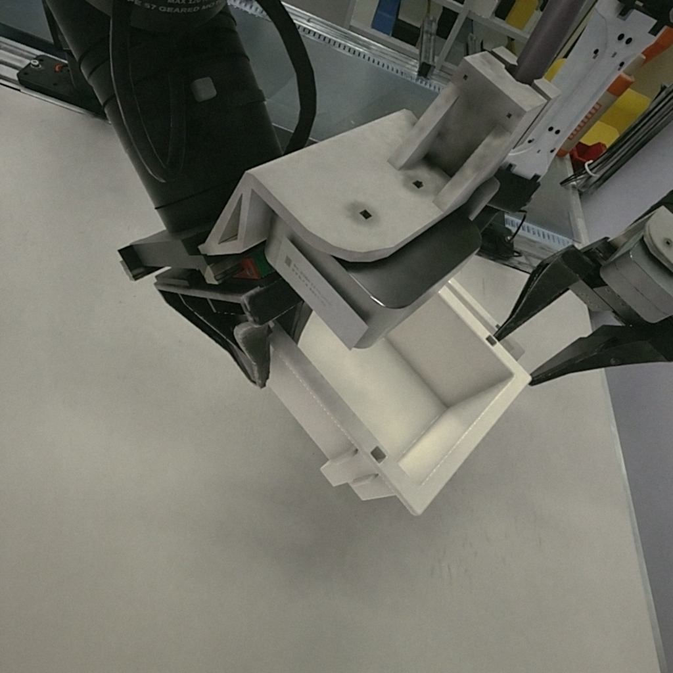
What's the 3D distance the spot at x=479, y=623 to the spot at x=367, y=414? -> 30.0 cm
What's the 3D distance the spot at x=447, y=116 to the spot at x=520, y=471? -> 52.1 cm
What's the 3D distance the spot at x=168, y=209 to the spot at x=248, y=46? -> 81.7 cm
Camera-to-spot at x=248, y=46 range? -> 77.9 cm
Depth ordering question: the spot at x=520, y=471 in front of the spot at x=168, y=209 relative to the camera? -> No
Please tell me the depth of the spot at x=479, y=623 as seen from the camera. -> 41.9 cm
Say which is nearer to the lens: the spot at x=447, y=116 or the spot at x=367, y=414. -> The spot at x=447, y=116
The spot at x=9, y=265 is how far from the camera? -> 44.8 cm
